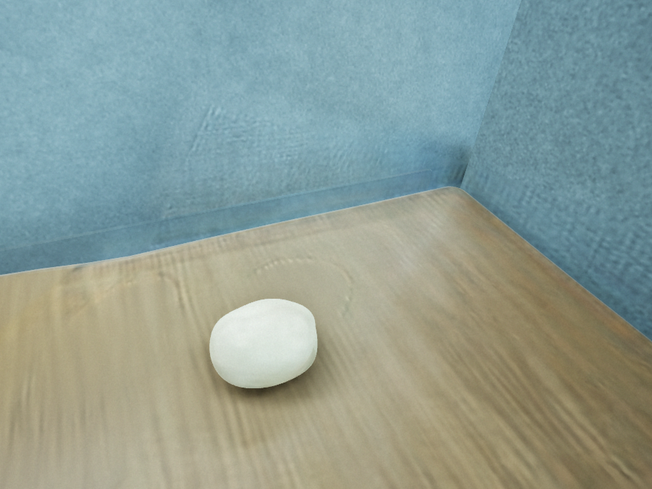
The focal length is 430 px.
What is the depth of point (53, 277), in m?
0.251
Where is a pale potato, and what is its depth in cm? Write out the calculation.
Location: (285, 335)
Edges: (210, 351), (317, 335)
Size in pixels = sqrt((317 - 210)^2 + (351 - 335)^2) = 108 px
Real size ≈ 4.9 cm
Distance = focal length * real size / size in pixels = 430 * 4.9 / 108 = 19.5 cm
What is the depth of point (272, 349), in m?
0.185
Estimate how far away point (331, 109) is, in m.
0.379
